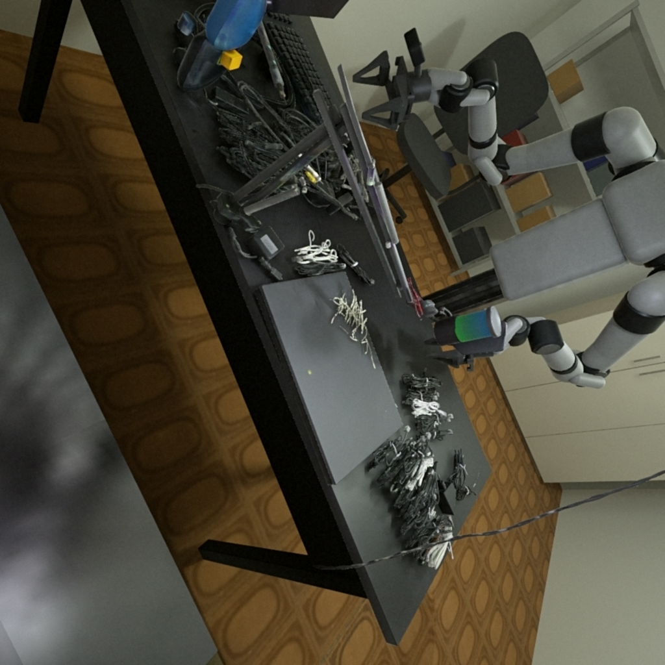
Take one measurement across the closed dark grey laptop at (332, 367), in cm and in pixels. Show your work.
Real span ≈ 35.8 cm
Edge pixels: (299, 279), (366, 457)
Apparent span = √((366 - 299)² + (457 - 279)²) = 190 px
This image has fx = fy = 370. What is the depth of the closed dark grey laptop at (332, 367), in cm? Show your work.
Distance = focal length · real span / apparent span = 370 · 35.8 / 190 = 69.7 cm
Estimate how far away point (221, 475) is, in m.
1.240
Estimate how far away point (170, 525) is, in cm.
108.8
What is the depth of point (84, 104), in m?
1.280
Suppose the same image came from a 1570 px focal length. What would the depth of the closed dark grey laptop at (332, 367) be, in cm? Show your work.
Distance = focal length · real span / apparent span = 1570 · 35.8 / 190 = 295.8 cm
